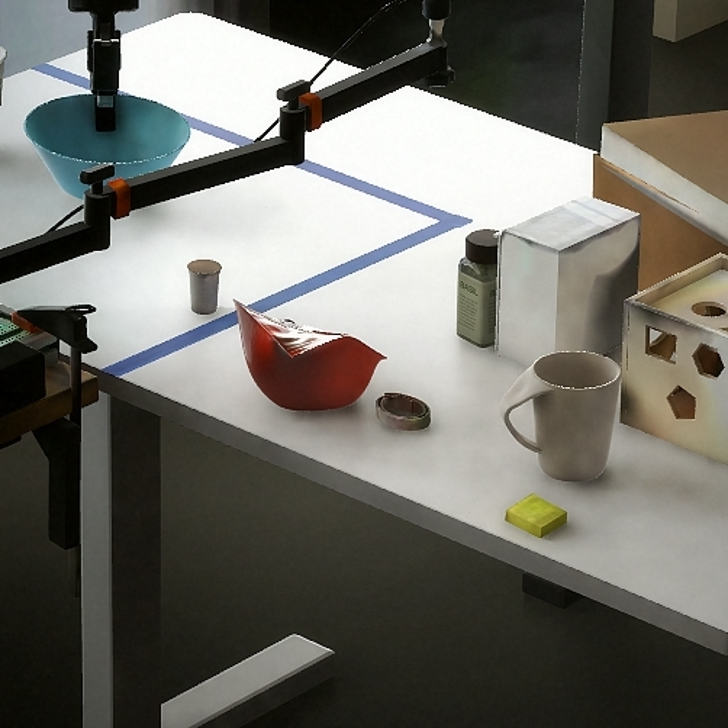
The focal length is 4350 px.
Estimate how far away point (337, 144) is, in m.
4.721
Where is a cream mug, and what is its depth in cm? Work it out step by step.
Position in the image: (559, 379)
Edge pixels: (546, 475), (567, 351)
Size in pixels = sqrt((567 - 546)**2 + (475 - 351)**2) = 126 px
Actual size ~ 11.7 cm
Distance from the camera = focal length * actual size / size in pixels = 4350 * 11.7 / 126 = 403.9 cm
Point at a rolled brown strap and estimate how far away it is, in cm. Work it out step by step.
Position in the image: (392, 419)
Edge pixels: (377, 411), (430, 411)
Size in pixels = 430 - 377 = 53 px
Actual size ~ 5.2 cm
Distance from the camera = focal length * actual size / size in pixels = 4350 * 5.2 / 53 = 426.8 cm
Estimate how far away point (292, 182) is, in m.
4.623
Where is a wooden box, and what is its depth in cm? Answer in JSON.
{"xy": [696, 402], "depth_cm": 405.5}
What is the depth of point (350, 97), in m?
4.109
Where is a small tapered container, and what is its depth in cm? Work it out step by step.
Position in the image: (203, 270)
Edge pixels: (204, 259), (204, 314)
Size in pixels = 314 - 259 = 55 px
Actual size ~ 5.4 cm
Distance from the camera = focal length * actual size / size in pixels = 4350 * 5.4 / 55 = 427.1 cm
